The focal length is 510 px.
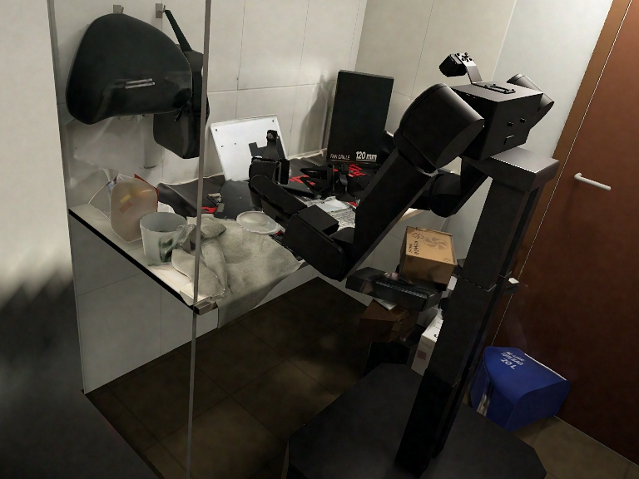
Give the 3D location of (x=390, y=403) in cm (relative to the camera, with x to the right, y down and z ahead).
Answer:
(23.1, 53.4, 164.9)

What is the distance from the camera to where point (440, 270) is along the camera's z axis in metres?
1.817

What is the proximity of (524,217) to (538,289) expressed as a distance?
94.6cm

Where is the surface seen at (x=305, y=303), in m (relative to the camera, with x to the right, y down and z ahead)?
(-0.067, 0.311, 2.477)

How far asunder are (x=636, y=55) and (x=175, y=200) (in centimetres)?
147.8

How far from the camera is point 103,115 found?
1.274m

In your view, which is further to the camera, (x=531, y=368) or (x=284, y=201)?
(x=531, y=368)

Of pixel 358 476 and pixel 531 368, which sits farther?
pixel 531 368

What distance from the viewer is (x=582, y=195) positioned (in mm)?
1752

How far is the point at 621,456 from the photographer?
1920 millimetres

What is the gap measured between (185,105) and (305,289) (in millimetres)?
1363

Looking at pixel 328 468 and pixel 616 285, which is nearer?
pixel 328 468

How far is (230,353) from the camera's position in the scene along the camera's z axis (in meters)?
2.087

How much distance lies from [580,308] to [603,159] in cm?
55.4

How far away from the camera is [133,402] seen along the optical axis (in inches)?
70.83

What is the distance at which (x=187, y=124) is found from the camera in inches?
56.26

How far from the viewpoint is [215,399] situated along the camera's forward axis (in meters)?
1.866
